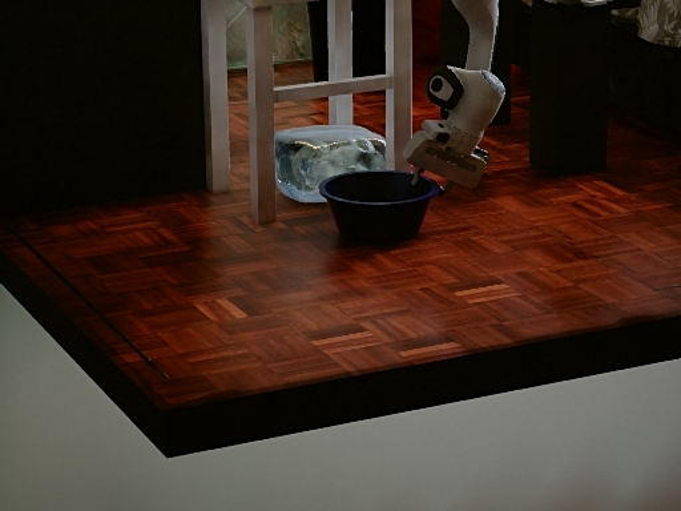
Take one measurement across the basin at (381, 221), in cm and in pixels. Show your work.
Physical size ≈ 21.9 cm
Edge pixels: (328, 206), (427, 206)
Size in the image = 427 − 328 = 99 px
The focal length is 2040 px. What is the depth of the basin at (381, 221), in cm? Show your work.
Distance = focal length × physical size ÷ size in the image = 2040 × 21.9 ÷ 99 = 451.3 cm
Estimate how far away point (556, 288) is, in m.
4.229
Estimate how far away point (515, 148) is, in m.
5.252
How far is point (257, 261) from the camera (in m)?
4.414
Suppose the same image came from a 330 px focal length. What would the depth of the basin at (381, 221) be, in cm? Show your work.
Distance = focal length × physical size ÷ size in the image = 330 × 21.9 ÷ 99 = 73.0 cm
